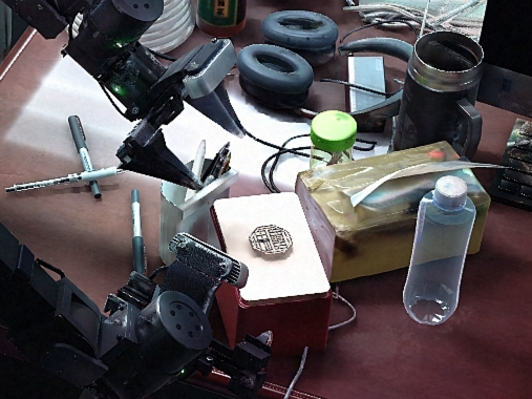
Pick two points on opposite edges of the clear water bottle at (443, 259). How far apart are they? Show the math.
Physical size: about 5.1 cm
Endpoints: (412, 254), (463, 263)
Size in pixels = sqrt((463 - 412)^2 + (263 - 254)^2) = 52 px
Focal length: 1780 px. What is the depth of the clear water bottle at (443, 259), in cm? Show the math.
Distance = focal length * physical size / size in pixels = 1780 * 5.1 / 52 = 174.6 cm
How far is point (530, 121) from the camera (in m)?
2.090
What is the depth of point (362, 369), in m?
1.802
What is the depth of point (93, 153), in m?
2.034
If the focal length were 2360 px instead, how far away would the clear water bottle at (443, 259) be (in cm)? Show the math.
Distance = focal length * physical size / size in pixels = 2360 * 5.1 / 52 = 231.5 cm
